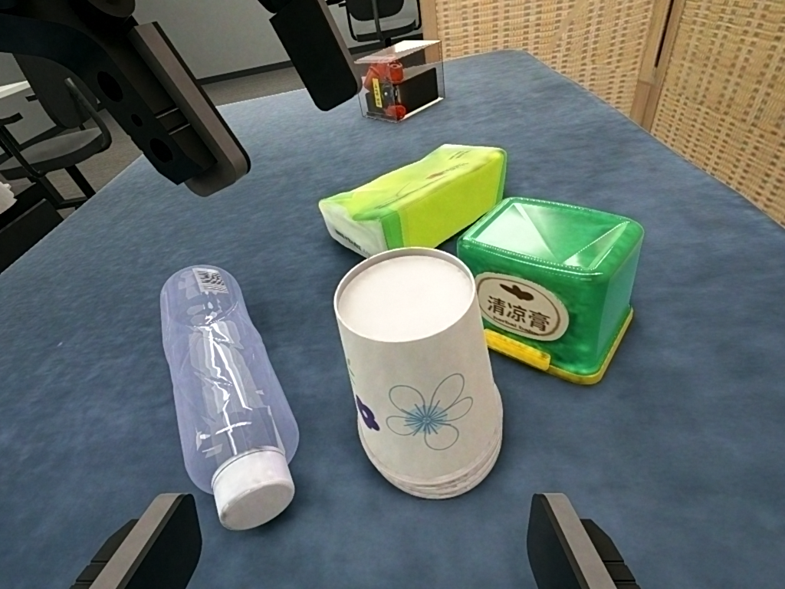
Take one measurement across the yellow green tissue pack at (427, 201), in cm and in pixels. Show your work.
Actual size ≈ 16.4 cm
Edge pixels: (338, 241), (505, 166)
Size in pixels = √((505 − 338)² + (241 − 166)²) = 183 px
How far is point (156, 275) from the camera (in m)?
0.379
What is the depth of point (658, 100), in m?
0.853
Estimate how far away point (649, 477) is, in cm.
17.5
